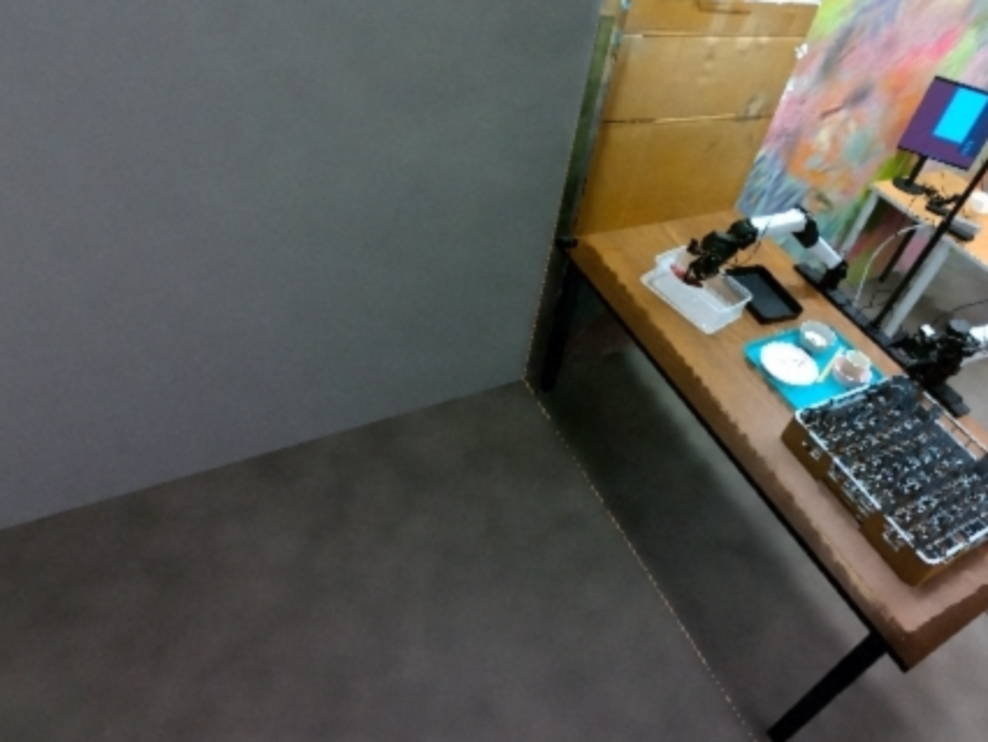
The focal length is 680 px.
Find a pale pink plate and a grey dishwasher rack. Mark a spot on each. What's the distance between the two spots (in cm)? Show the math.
Pale pink plate: pixel (771, 353), depth ~ 220.2 cm
Grey dishwasher rack: pixel (935, 439), depth ~ 198.7 cm
Gap across the image ~ 48.4 cm
Depth gap = 220.2 - 198.7 = 21.5 cm
Distance = sqrt(gap across the image**2 + depth gap**2) = sqrt(48.4**2 + 21.5**2) = 53.0 cm
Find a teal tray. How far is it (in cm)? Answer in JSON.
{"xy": [805, 393], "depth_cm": 209.8}
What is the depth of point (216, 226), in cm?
177.7
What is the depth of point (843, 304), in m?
2.47
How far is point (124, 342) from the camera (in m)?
1.85
